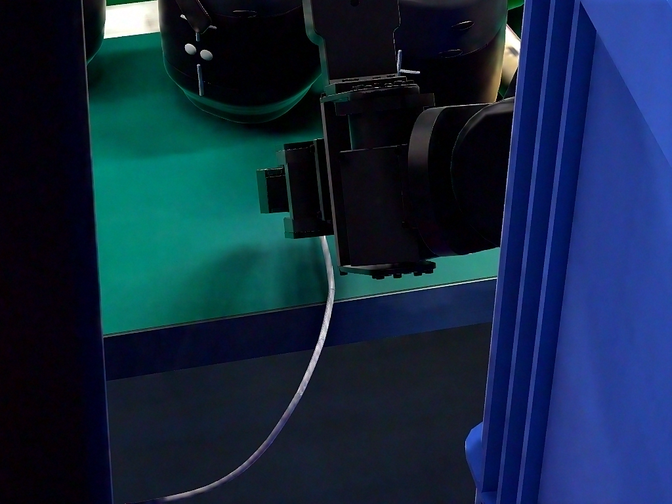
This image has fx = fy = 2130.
Report the depth value at the white cable at (296,399). Answer in a sentence. -> Its depth is about 1.30 m.
camera to the point at (99,117) longer than camera to the point at (377,483)? Write 1 for yes and 0 for no. -> 0
Is the point at (429,308) or is the point at (417,186) the farther one from the camera? Tell me briefly. -> Looks like the point at (429,308).
Estimate, in the real 3D scene, the distance from the white cable at (296,399) to the point at (373,388). Tell me briefly. -> About 1.07 m.
is the point at (373,388) behind the point at (253,333) depth-wise
Write 1 for yes and 0 for no. -> 1
Is distance camera to the point at (289,52) smaller than 0.8 m? Write 1 for yes and 0 for no. -> 0
Any idea how far the point at (377,483) is from the point at (417,186)? Answer in a sentence. -> I'd say 1.23 m.
